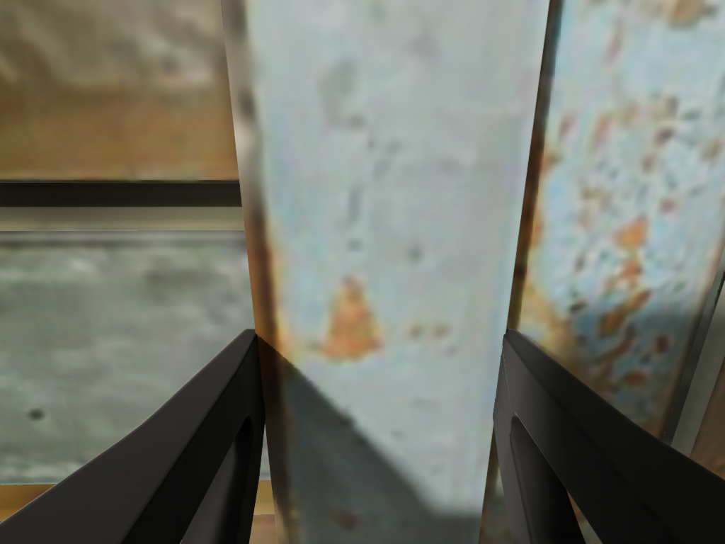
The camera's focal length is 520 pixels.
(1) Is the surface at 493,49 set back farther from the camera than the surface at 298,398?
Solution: No
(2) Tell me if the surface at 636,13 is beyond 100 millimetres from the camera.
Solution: No
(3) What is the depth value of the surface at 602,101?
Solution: 86 millimetres
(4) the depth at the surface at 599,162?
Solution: 90 millimetres
